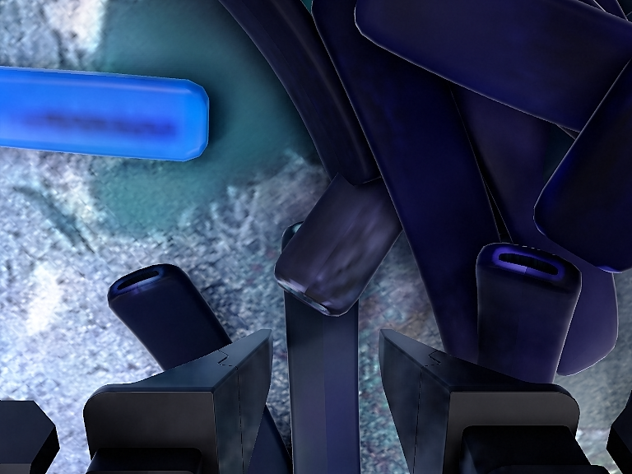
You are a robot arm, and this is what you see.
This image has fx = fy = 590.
Query: What's the horizontal offset of the surface at column 30, row 33 from the tool tip in this view? Tell me briefly.
Result: I'd say 8.7 cm left.
Query: In the image from the wrist camera, what shift lines the gripper up on the surface at column 57, row 228? Tell me briefly.
Result: 8.9 cm left and 3.8 cm up.
Query: The surface at column 71, row 364 — how much sideways and how much up or down to line up? Tell me briefly.
Result: 9.2 cm left and 1.4 cm down to line up with the surface at column 71, row 364.
Query: If we only count the gripper's forward direction, how far is the surface at column 30, row 33 from the fingertips? Tell me briefly.
Result: About 0.6 cm along the axis.
